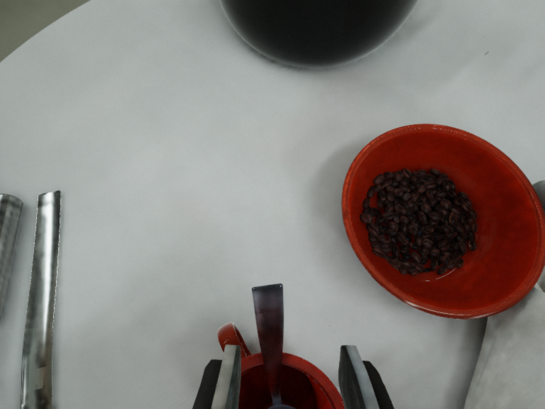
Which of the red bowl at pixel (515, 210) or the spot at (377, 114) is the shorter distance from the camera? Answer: The red bowl at pixel (515, 210).
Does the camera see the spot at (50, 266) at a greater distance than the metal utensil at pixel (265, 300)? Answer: Yep.
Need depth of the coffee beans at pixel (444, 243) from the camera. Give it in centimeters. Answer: About 29.8 cm.
